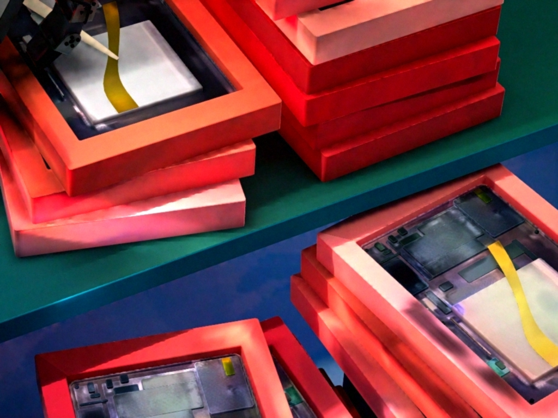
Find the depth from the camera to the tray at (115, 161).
1.59 m

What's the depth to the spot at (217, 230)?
1.67 m

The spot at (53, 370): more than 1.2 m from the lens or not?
yes

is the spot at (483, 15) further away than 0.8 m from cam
yes

